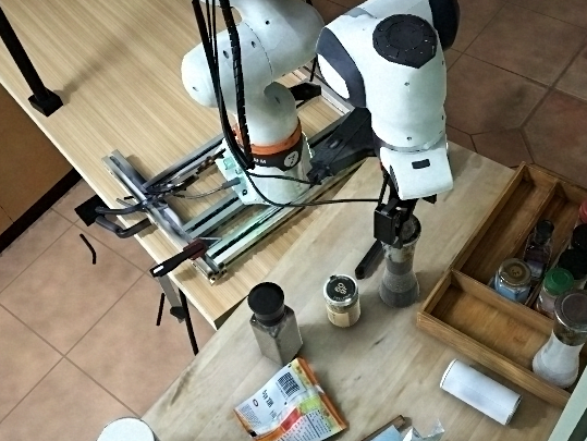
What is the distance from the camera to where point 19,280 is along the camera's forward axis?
2.442 metres

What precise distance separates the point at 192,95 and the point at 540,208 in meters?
0.616

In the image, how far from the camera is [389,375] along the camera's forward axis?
44.00 inches

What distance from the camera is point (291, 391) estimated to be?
42.48 inches

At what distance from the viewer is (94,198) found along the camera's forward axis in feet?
8.123

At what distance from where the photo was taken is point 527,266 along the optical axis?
109.8 cm

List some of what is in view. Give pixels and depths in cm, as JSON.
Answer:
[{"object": "salt grinder", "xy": [569, 334], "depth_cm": 93.5}, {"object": "glass spice jar", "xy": [264, 321], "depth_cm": 104.0}]

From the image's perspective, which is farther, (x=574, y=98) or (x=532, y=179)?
(x=574, y=98)

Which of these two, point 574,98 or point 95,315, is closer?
point 95,315

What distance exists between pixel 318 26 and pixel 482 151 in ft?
4.933

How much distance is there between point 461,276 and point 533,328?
0.138 meters

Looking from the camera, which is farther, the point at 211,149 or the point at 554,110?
the point at 554,110

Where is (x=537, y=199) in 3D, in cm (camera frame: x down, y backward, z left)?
(-3.7, -126.1, -43.6)

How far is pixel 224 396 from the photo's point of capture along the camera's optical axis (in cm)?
113.1

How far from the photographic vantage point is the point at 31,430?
2.124m

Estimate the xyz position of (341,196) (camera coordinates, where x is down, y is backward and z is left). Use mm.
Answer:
(-45, -1329, -90)

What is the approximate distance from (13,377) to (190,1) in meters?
1.273

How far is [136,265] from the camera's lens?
2418 millimetres
